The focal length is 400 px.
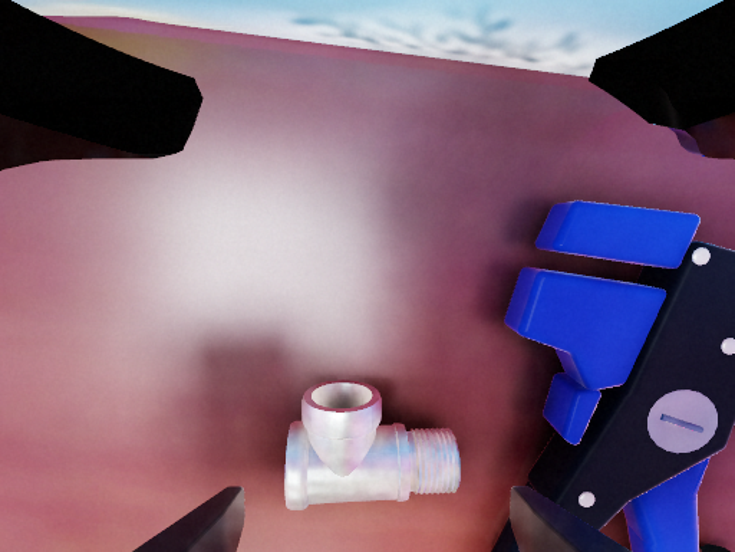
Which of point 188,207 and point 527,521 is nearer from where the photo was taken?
point 527,521

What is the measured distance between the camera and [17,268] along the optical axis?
0.135 metres

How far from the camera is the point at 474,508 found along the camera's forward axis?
0.146 metres

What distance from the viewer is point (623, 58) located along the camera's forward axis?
0.014 metres

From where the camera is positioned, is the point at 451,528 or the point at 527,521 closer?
the point at 527,521

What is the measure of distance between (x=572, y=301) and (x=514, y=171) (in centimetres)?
4.5

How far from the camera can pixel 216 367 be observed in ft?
0.457

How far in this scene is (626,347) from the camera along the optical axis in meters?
0.121

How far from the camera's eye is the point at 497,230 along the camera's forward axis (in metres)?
0.135

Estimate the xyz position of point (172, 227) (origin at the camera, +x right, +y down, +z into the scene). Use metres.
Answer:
(-0.065, -0.016, 0.134)

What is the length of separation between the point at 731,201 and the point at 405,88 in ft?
0.377

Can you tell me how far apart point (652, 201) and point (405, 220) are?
83 mm

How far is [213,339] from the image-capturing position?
0.453 feet

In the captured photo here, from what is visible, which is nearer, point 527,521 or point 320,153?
point 527,521

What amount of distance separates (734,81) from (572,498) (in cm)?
14.2

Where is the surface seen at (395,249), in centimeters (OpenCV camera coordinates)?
(0.9, -0.9, 13.5)

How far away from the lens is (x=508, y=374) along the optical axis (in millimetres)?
140
